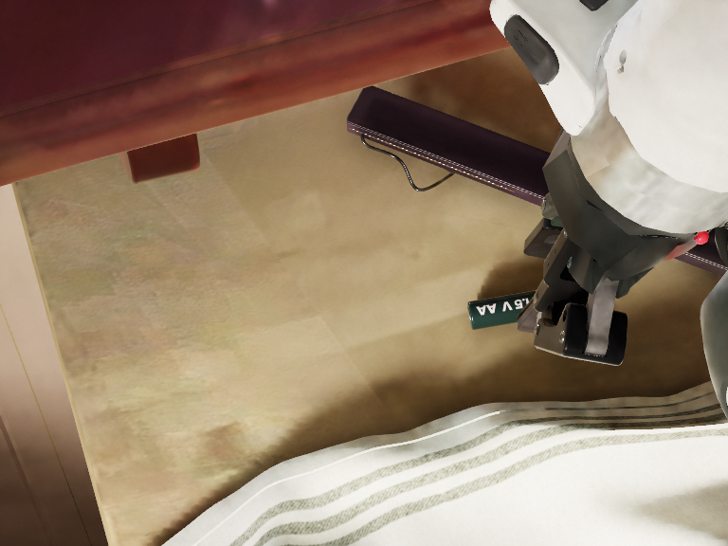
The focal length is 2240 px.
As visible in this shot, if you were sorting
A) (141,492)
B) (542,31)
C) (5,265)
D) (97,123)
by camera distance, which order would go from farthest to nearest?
(5,265), (141,492), (97,123), (542,31)

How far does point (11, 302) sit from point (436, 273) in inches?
15.77

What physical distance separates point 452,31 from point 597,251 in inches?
5.54

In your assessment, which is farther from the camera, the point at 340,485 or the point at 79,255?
the point at 79,255

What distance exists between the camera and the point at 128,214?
1147 mm

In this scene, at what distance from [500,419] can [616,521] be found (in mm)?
73

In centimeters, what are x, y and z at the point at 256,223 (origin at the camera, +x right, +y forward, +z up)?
(-5.5, 114.1, 2.5)

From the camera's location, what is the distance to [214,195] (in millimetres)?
1151

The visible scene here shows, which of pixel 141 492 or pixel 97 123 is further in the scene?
pixel 141 492

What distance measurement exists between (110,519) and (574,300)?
0.244 m

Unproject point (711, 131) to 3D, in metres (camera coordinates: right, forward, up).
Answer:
(0.125, 0.807, 0.051)

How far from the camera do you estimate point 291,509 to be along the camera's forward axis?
1.036m

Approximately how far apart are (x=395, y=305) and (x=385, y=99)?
111 millimetres

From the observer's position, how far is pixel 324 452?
104.7cm

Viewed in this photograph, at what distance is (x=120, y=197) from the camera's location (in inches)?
45.39

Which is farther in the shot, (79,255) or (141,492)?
(79,255)

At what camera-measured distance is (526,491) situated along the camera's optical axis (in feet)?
3.396

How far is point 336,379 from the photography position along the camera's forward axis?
1092 millimetres

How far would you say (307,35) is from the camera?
1.005m

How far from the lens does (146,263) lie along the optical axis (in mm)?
1132

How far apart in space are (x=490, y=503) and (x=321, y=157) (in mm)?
221

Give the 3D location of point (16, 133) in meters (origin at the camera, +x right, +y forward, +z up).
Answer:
(-0.154, 0.989, 0.062)

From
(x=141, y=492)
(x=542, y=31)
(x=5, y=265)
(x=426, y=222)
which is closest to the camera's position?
(x=542, y=31)
